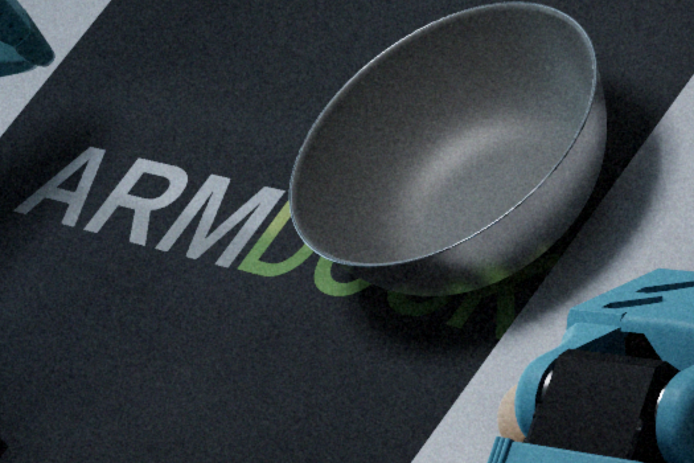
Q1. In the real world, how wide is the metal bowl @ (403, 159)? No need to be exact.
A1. 12 cm

